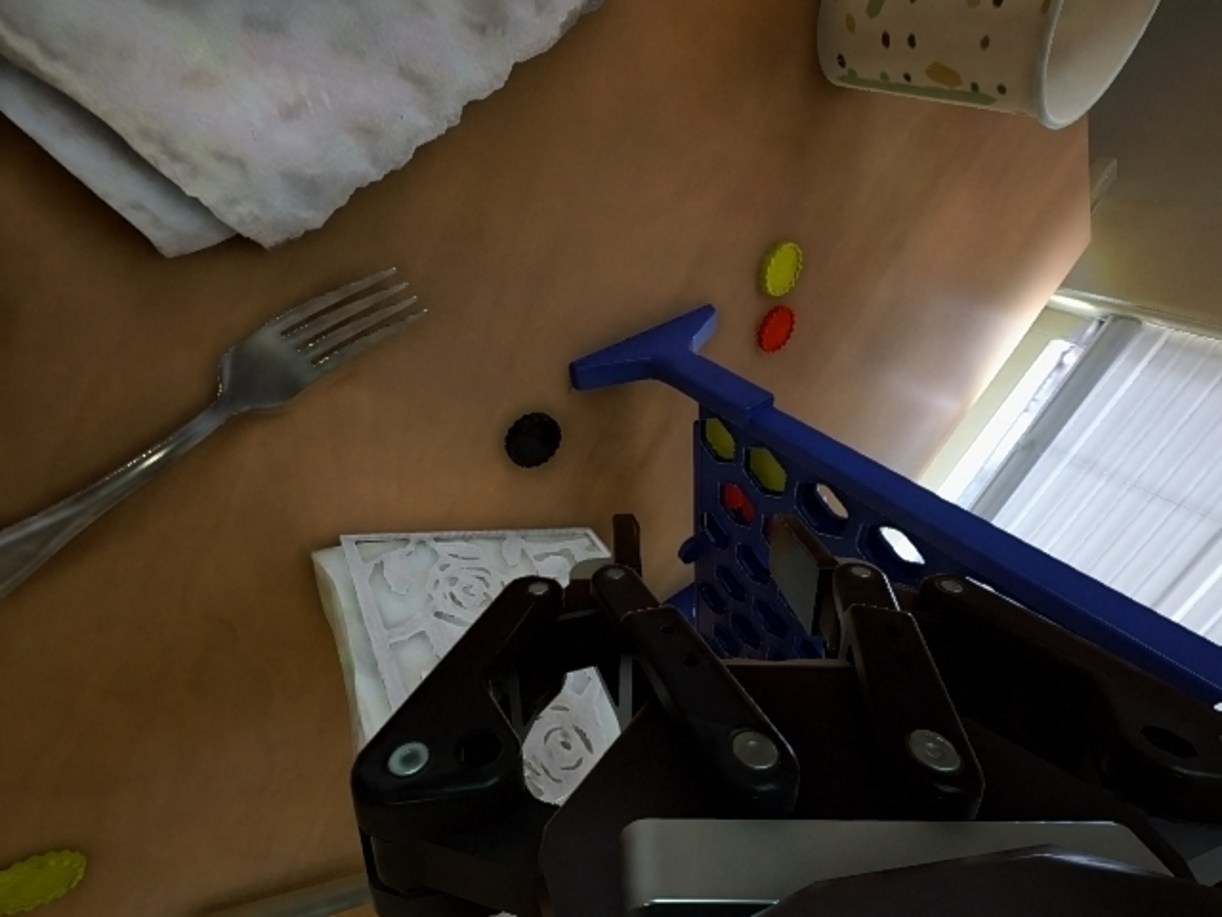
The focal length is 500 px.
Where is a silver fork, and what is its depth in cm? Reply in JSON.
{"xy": [247, 383], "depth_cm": 18.2}
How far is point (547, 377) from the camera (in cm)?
26.0
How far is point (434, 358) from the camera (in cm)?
22.1
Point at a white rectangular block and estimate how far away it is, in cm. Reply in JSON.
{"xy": [400, 566], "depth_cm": 23.5}
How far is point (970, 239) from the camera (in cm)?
44.1
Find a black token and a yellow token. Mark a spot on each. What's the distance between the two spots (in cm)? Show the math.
Black token: at (535, 428), depth ~ 26.6 cm
Yellow token: at (25, 879), depth ~ 22.8 cm
Difference across the image ~ 30.8 cm
Depth difference = 26.6 - 22.8 = 3.8 cm
Total distance = sqrt(difference across the image**2 + depth difference**2) = sqrt(30.8**2 + 3.8**2) = 31.0 cm
